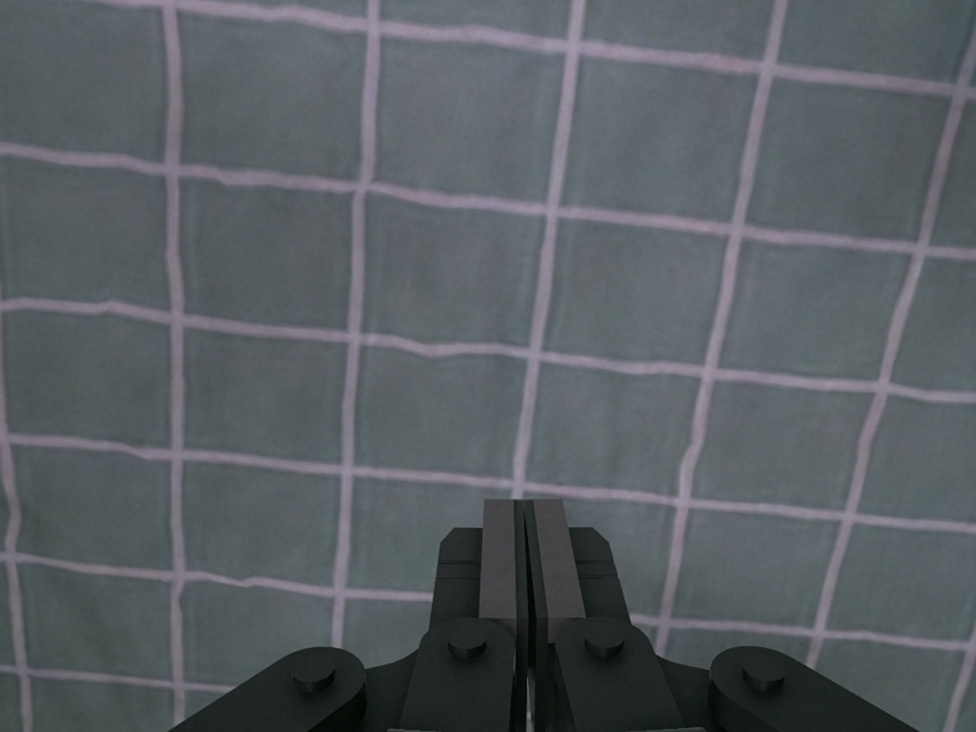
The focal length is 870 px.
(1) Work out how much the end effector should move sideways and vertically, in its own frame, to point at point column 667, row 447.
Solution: Go 44 millimetres to the right and 19 millimetres down.
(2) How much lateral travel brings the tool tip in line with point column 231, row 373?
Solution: 75 millimetres to the left, approximately.
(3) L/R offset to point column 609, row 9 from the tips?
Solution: About 23 millimetres to the right, I think.
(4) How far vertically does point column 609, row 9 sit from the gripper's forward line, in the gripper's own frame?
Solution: Jog 93 millimetres up.
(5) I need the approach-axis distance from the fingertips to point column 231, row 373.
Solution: Around 93 millimetres to go.
